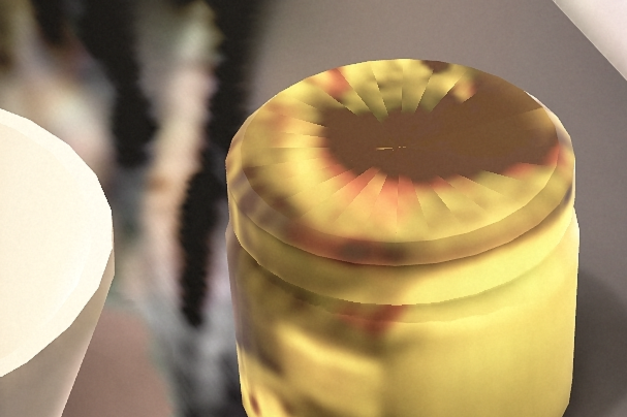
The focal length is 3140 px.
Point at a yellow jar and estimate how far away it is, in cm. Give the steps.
Location: (424, 237)
Opposite edges: (230, 284), (578, 264)
Span in the image = √((578 - 230)² + (284 - 264)²) = 349 px
True span ≈ 6.6 cm
Depth = focal length × true span / span in the image = 3140 × 6.6 / 349 = 59.4 cm
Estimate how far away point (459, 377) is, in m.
0.583
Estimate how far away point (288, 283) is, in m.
0.582
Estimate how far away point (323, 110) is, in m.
0.600
